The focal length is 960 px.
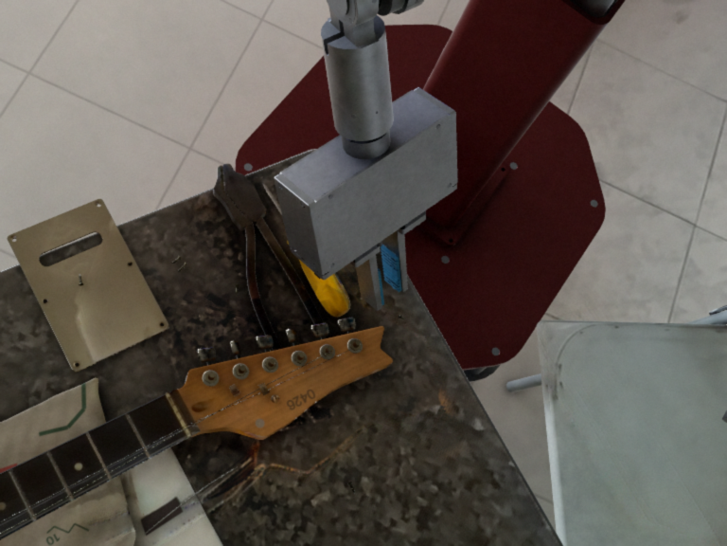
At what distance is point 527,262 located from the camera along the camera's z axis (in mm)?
1462

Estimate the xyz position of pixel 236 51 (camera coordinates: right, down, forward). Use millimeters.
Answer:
(-246, -427, 1849)

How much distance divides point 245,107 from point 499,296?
2.191 ft

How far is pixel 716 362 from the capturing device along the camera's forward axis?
1.35 meters

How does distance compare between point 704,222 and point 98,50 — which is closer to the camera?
point 98,50

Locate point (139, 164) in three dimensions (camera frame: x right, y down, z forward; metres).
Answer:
(-0.403, -0.195, 1.723)

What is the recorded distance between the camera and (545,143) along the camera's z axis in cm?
154.6

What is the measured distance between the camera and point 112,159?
67.53 inches

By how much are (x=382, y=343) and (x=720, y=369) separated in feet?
2.21

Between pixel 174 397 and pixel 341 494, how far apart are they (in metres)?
0.17

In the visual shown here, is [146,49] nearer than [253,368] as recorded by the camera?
No

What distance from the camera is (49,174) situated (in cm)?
168.0

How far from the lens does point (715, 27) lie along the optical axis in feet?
7.01

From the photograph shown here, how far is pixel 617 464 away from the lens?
1263 mm

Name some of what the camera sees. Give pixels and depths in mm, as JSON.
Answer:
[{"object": "beige cover plate", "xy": [107, 301], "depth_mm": 842}, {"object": "guitar", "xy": [276, 378], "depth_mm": 810}]

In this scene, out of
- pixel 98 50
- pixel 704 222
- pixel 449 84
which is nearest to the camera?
pixel 449 84

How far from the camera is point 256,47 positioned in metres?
1.86

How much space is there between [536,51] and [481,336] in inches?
19.40
